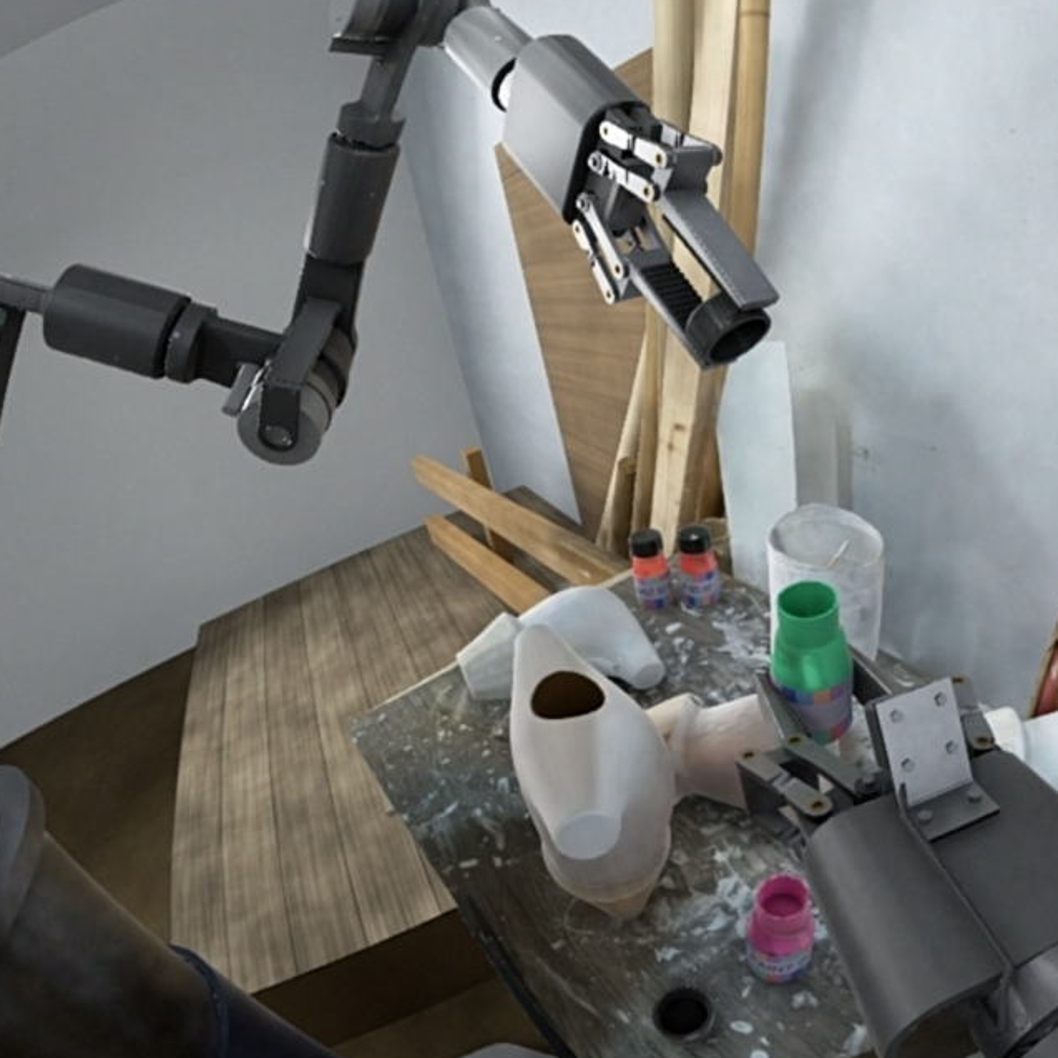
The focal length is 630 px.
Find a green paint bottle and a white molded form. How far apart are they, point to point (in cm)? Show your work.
Green paint bottle: pixel (814, 668), depth ≈ 26.9 cm
White molded form: pixel (585, 743), depth ≈ 28.6 cm
Gap in the image plane ≈ 10.8 cm
Depth gap = 28.6 - 26.9 = 1.7 cm
Straight-line distance = √(gap in the image plane² + depth gap²) = √(10.8² + 1.7²) = 10.9 cm
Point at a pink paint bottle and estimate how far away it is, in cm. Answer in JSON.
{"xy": [789, 929], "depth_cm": 29.8}
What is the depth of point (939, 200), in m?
0.54
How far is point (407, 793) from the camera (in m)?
0.53
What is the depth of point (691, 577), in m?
0.66
